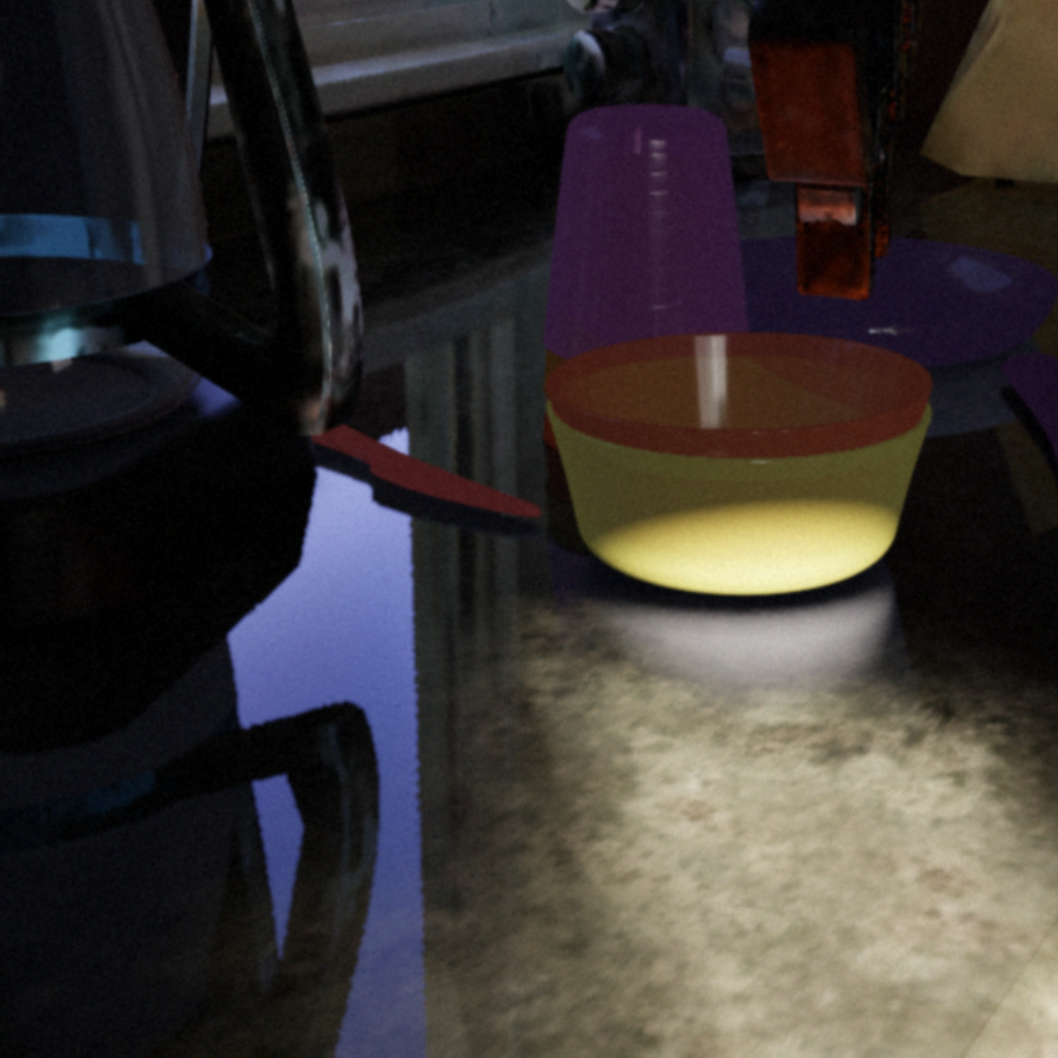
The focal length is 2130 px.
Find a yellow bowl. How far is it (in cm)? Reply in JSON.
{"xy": [807, 498], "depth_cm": 61.7}
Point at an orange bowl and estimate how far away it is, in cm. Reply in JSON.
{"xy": [827, 387], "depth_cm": 70.7}
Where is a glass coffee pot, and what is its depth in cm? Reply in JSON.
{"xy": [92, 260], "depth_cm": 63.4}
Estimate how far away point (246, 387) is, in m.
0.639
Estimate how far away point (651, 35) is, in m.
1.324
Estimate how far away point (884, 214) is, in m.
0.625
